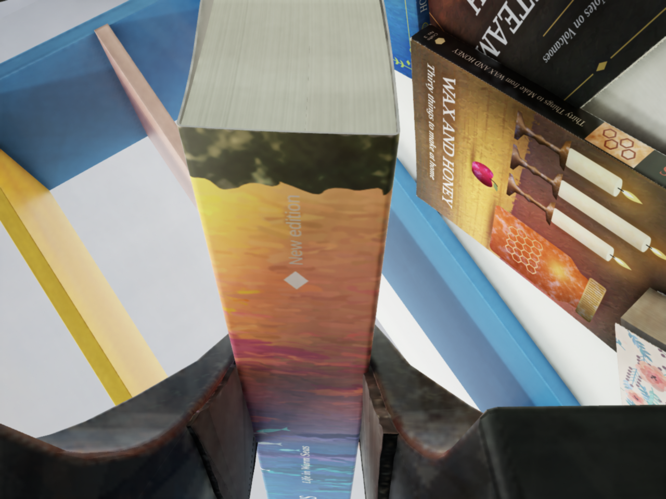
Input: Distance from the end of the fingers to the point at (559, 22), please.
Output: ~16.5 cm
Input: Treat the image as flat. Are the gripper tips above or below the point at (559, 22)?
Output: below
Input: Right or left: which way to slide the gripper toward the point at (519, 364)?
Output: right
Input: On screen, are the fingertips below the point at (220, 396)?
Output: no
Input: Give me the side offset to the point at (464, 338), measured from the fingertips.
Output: right by 13.2 cm
